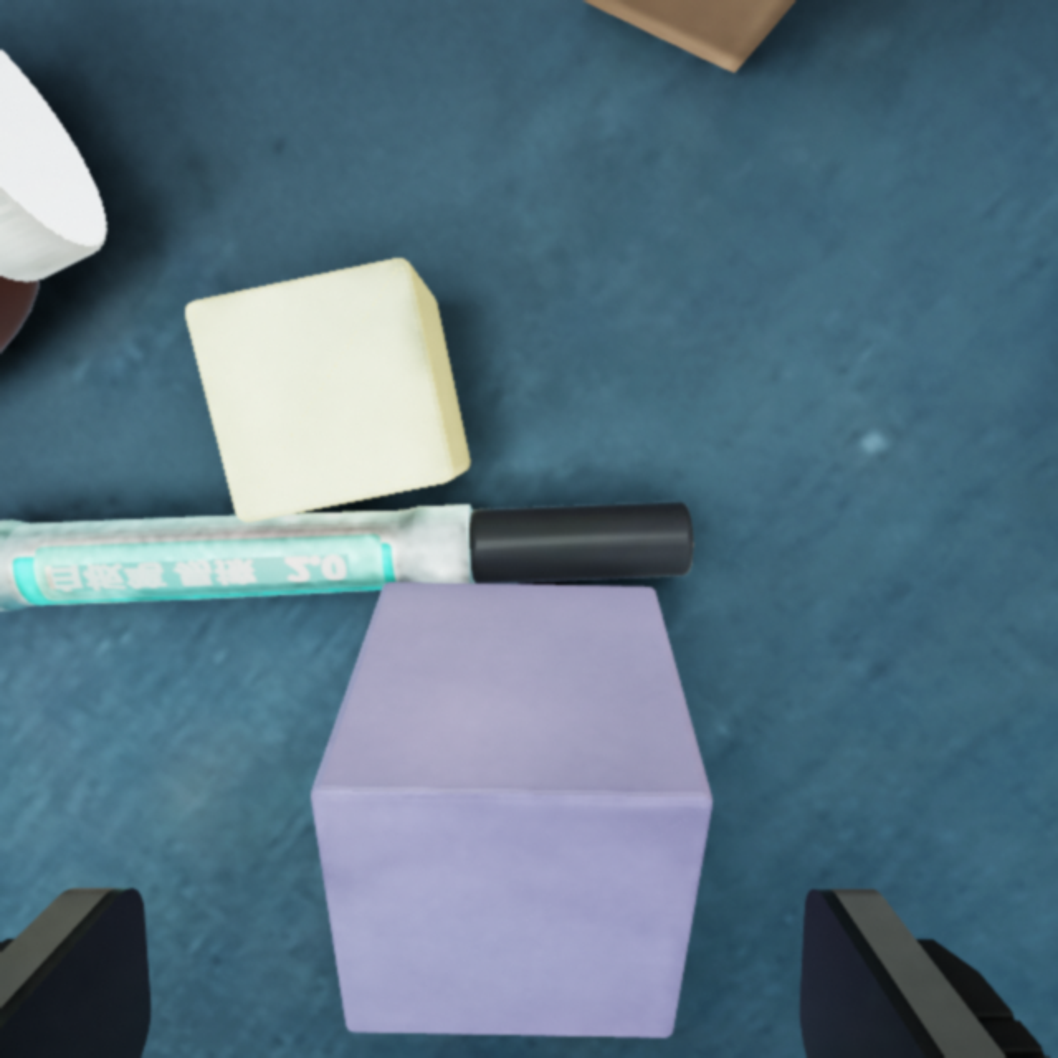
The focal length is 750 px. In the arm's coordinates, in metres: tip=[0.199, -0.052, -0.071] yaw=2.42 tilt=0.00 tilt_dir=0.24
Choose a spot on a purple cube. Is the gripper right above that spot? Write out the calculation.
Purple cube: at (551, 748)
Going straight down, the gripper lands at: (480, 900)
Error right in the picture ~ 0.010 m
Error up in the picture ~ 0.021 m
Picture right, in the arm's axes = (cos(yaw), sin(yaw)) = (cos(2.42), sin(2.42)) = (-0.751, 0.661)
Picture up, in the arm's axes = (-sin(yaw), cos(yaw)) = (-0.661, -0.751)
Move = error right * picture right + error up * picture up = 0.010 * (-0.751, 0.661) + 0.021 * (-0.661, -0.751) = (-0.021, -0.009) m
New position = tip + move = (0.199, -0.052) + (-0.021, -0.009) = (0.178, -0.061) m
Length of the move = sqrt((-0.021)**2 + (-0.009)**2) = 0.023 m
Lined up (within 0.02 m)? 0.023 >= 0.02, so no
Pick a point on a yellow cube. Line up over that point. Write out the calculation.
Yellow cube: at (364, 354)
Going straight down, the gripper lands at: (480, 900)
Error right in the picture ~ -0.019 m
Error up in the picture ~ 0.073 m
Picture right, in the arm's axes = (cos(yaw), sin(yaw)) = (cos(2.42), sin(2.42)) = (-0.751, 0.661)
Picture up, in the arm's axes = (-sin(yaw), cos(yaw)) = (-0.661, -0.751)
Move = error right * picture right + error up * picture up = -0.019 * (-0.751, 0.661) + 0.073 * (-0.661, -0.751) = (-0.034, -0.067) m
New position = tip + move = (0.199, -0.052) + (-0.034, -0.067) = (0.165, -0.119) m
Length of the move = sqrt((-0.034)**2 + (-0.067)**2) = 0.075 m
Lined up before moving (within 0.02 m)? 0.075 >= 0.02, so no
